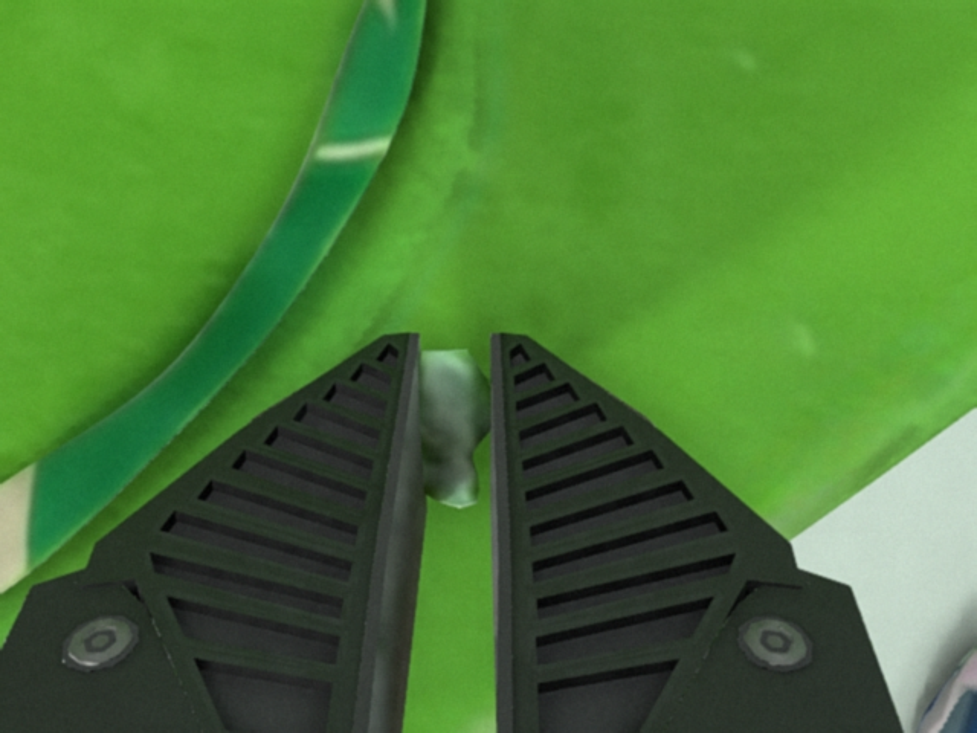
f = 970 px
> Ignoring left-right and up-down, how far ahead of the fingers along the tool axis is the green leaf-print fabric strip? No need to be exact.
Around 1 centimeter
> hand lined up w/ the green leaf-print fabric strip to within 3 centimeters?
No
